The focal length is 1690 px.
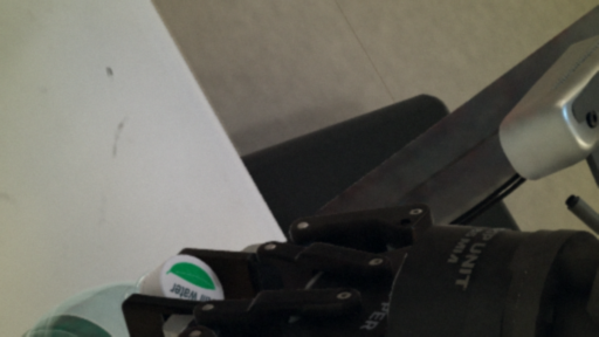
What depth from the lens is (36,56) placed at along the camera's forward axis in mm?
1100

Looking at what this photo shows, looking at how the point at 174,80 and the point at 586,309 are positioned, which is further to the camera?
the point at 174,80

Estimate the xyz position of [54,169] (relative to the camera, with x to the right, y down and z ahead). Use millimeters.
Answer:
(-154, 0, 1065)

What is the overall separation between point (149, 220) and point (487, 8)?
1.405 m

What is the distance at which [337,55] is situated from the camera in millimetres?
2167

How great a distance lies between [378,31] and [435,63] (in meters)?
0.099

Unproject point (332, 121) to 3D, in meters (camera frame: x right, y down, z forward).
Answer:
(0.041, -0.059, 2.101)

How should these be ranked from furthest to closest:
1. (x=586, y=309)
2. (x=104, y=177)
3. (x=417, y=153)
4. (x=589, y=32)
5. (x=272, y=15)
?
1. (x=272, y=15)
2. (x=417, y=153)
3. (x=589, y=32)
4. (x=104, y=177)
5. (x=586, y=309)

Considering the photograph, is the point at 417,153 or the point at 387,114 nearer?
the point at 417,153

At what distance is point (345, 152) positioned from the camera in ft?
6.234

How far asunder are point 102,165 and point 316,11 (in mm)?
1121

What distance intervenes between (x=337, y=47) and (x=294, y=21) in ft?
0.228

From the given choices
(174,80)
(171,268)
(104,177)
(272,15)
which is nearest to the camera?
(171,268)

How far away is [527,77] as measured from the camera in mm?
1479

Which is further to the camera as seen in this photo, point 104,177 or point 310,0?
point 310,0

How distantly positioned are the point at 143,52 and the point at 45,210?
0.166m

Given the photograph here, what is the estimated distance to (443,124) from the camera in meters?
1.549

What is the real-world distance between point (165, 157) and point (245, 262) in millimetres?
444

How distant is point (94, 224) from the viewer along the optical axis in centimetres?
106.3

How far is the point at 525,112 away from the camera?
53.5 cm

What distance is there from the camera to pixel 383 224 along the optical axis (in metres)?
0.690

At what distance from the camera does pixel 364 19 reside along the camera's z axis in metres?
2.237

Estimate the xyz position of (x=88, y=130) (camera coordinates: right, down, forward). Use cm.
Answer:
(-13.7, -2.5, 109.8)
